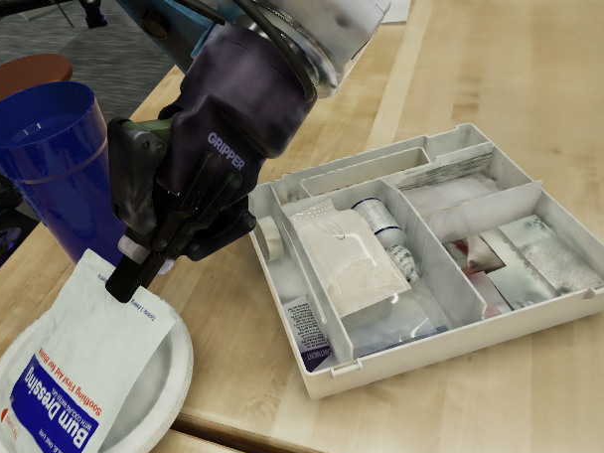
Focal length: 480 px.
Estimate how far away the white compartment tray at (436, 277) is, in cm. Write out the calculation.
Real span ≈ 23.2 cm
Opposite edges: (272, 295), (562, 206)
Span in pixels = √((562 - 272)² + (295 - 206)²) = 303 px
Distance from the camera = focal length · real span / span in pixels = 480 · 23.2 / 303 = 36.8 cm
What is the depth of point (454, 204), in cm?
40.6
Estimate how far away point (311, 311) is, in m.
0.378
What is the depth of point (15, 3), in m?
0.725
